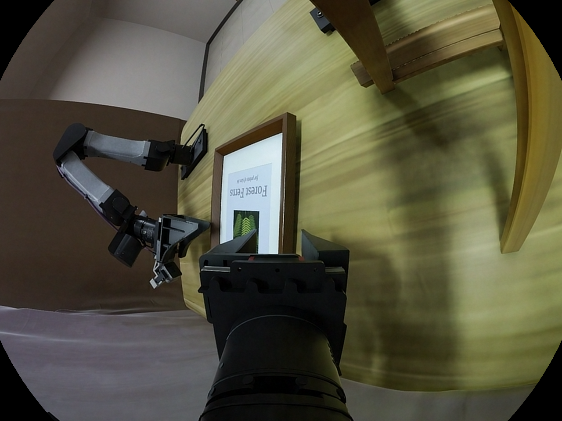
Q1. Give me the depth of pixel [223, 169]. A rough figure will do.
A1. 17 inches

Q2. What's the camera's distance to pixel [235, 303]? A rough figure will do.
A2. 4 inches

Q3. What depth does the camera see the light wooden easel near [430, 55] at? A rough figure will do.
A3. 4 inches

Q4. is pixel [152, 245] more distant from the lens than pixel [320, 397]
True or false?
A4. true

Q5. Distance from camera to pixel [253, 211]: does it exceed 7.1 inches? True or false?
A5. true

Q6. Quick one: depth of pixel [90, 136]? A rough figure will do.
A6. 15 inches

